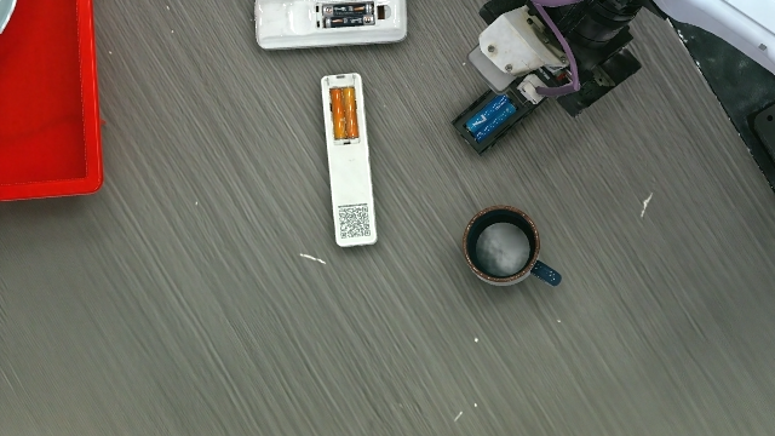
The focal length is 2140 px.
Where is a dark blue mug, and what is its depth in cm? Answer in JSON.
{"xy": [486, 245], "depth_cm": 185.6}
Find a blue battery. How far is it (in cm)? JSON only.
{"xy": [477, 136], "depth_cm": 185.5}
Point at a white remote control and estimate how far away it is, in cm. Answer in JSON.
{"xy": [345, 194], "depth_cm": 185.1}
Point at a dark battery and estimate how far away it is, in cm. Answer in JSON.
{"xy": [356, 19], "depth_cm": 186.2}
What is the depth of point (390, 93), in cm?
187.7
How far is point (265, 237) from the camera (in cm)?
187.5
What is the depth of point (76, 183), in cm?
180.9
